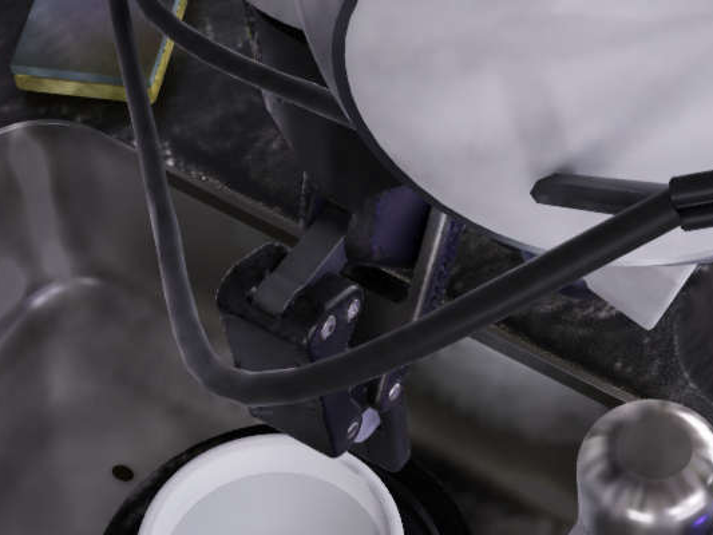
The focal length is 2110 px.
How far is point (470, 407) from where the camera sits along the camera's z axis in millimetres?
965

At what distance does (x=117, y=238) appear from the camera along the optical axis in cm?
105.3

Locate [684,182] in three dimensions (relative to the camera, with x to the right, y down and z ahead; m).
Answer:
(0.037, -0.010, 0.238)

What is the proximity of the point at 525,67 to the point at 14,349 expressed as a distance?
83.4 cm

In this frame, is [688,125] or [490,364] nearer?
[688,125]

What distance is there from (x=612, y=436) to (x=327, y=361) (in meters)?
0.308

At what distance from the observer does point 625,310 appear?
413 mm

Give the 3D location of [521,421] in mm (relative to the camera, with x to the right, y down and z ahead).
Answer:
(74, 70, 947)

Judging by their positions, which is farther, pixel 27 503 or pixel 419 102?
pixel 27 503

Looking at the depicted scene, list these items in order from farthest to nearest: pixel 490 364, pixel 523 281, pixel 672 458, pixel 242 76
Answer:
1. pixel 490 364
2. pixel 672 458
3. pixel 242 76
4. pixel 523 281

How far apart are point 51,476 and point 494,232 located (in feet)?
2.489

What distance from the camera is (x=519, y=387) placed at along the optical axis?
92.6 centimetres

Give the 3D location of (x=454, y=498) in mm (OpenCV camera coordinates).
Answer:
(47, 111, 1013)

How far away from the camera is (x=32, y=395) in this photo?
1070 millimetres

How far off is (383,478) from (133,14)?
250 millimetres

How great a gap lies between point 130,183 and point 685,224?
0.777m

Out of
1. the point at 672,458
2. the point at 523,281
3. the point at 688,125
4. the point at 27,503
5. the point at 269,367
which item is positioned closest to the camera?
the point at 523,281

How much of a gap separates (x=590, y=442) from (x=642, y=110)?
308 mm

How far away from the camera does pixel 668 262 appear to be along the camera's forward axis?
0.304 meters

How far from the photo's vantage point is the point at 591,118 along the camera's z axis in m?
0.273

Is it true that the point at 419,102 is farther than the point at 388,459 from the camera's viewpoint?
No

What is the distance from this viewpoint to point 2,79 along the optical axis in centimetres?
101.0

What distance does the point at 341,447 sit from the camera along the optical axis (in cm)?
52.0
